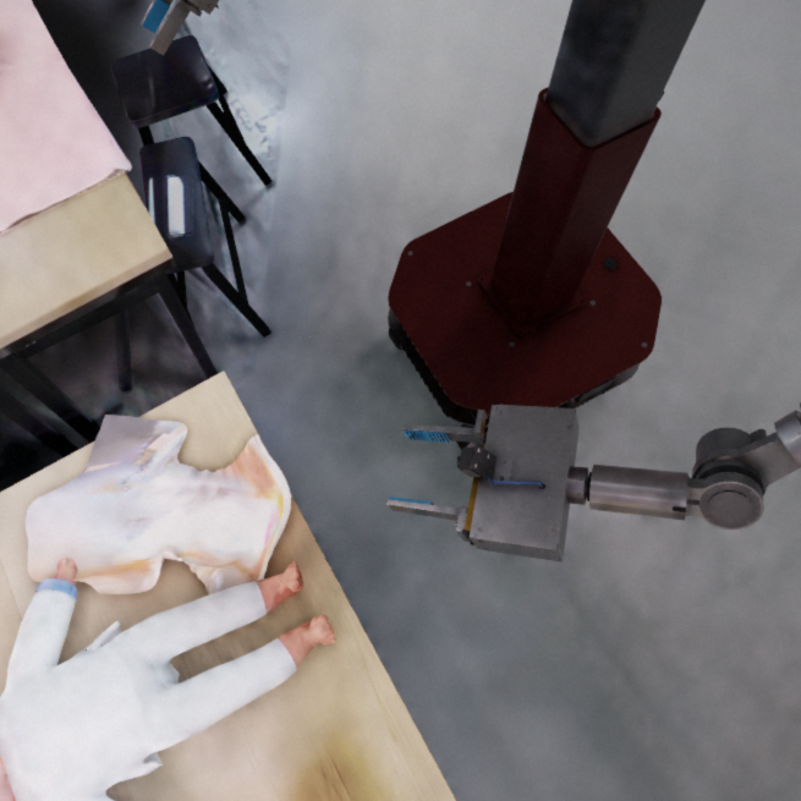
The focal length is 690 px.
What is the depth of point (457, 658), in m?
1.573
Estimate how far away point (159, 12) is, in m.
1.029
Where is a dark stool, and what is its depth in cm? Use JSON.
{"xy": [190, 254], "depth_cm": 152.7}
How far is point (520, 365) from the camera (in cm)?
148.2
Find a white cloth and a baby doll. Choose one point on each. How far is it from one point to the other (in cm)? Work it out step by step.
White cloth: at (171, 514), depth ~ 95.9 cm
Baby doll: at (45, 731), depth ~ 77.9 cm
Gap across the image ~ 24.5 cm
Depth gap = 95.9 - 77.9 = 18.0 cm
Distance = sqrt(gap across the image**2 + depth gap**2) = sqrt(24.5**2 + 18.0**2) = 30.4 cm
